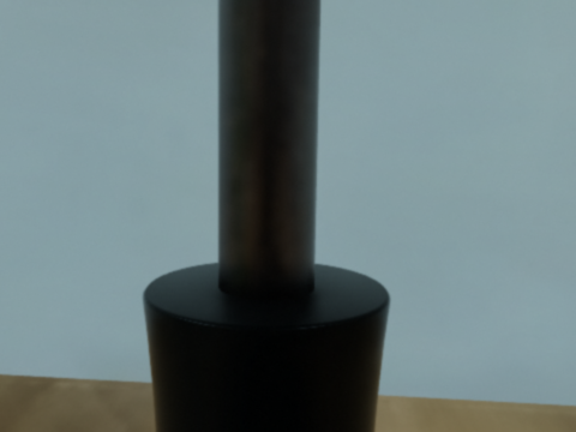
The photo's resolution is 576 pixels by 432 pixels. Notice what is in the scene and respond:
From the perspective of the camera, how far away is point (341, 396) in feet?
0.235

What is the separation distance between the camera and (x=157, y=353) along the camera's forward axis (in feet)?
0.244

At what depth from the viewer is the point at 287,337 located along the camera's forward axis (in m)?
0.067

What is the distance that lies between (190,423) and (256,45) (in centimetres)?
4.7

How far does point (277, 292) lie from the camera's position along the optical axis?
0.077 meters

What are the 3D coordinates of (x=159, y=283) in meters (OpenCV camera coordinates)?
(-0.018, 0.010, 0.083)

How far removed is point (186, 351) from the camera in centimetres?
7.0

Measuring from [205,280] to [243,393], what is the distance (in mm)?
22

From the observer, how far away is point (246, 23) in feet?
0.236

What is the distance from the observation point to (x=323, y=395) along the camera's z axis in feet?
0.229

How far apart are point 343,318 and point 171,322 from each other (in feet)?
0.068

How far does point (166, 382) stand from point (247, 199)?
25 mm

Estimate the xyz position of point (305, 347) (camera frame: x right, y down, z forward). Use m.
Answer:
(0.002, 0.015, 0.067)

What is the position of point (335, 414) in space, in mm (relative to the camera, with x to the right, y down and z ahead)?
(6, 24, 72)

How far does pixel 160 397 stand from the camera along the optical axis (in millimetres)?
76

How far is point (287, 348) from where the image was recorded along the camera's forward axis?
6.7cm

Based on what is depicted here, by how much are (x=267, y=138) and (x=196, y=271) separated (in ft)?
0.091
